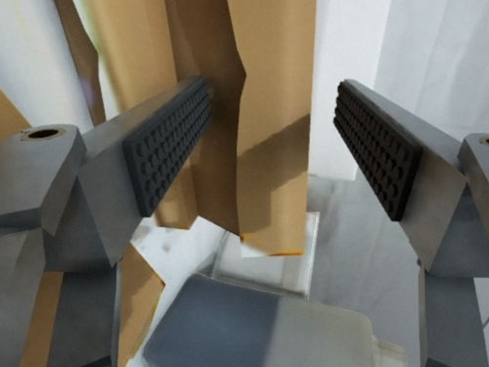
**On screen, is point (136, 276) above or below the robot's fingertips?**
below

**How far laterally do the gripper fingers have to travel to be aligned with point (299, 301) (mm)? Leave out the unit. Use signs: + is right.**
+25

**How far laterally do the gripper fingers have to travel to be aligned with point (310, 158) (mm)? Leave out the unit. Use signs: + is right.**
+45

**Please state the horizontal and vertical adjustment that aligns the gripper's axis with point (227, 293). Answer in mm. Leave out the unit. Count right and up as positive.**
[-45, -205]

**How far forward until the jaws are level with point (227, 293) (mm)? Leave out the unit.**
50

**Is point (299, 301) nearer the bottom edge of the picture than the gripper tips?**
yes

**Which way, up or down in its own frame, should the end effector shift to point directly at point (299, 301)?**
down

